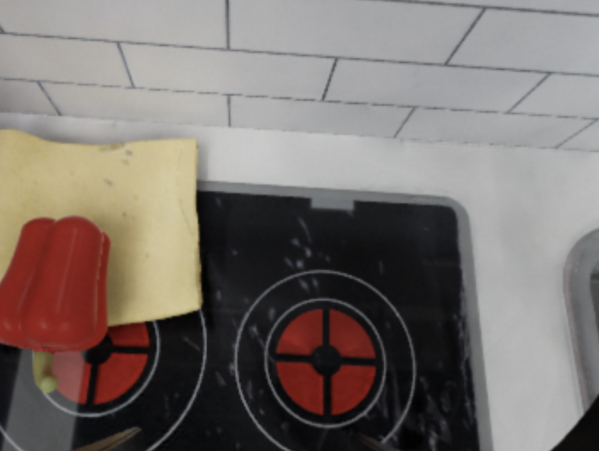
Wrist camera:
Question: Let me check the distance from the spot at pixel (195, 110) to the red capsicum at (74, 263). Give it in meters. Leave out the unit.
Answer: 0.110

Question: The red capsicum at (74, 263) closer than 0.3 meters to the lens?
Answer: yes

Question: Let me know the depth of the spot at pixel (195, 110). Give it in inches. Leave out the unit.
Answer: 10.2

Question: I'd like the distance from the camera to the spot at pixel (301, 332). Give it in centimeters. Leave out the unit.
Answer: 24.6

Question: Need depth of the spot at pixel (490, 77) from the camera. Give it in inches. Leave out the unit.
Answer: 9.0

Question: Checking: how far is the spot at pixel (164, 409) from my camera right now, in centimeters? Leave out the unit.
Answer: 22.7

